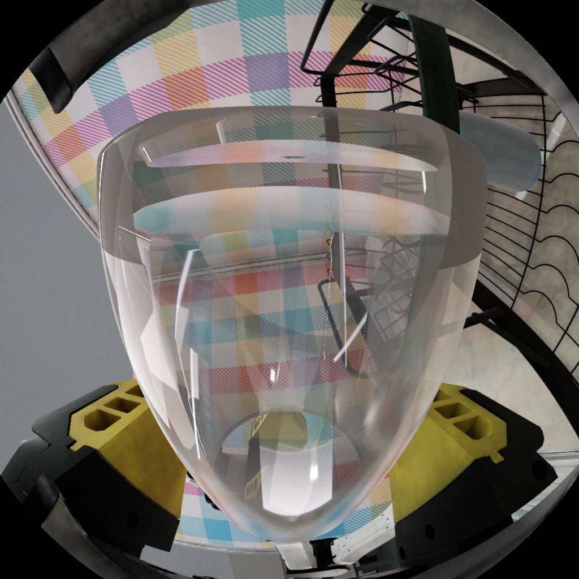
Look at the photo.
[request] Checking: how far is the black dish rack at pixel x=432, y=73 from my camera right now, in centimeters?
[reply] 5.7 cm
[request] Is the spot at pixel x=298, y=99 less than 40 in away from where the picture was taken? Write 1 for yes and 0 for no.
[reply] 1
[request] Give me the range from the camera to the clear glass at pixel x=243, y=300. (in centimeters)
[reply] 8.3 cm
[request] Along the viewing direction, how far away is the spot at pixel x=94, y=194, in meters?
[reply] 0.492 m
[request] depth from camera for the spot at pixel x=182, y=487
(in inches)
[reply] 2.5 in
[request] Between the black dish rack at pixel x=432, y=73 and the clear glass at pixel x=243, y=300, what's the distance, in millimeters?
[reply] 125 mm
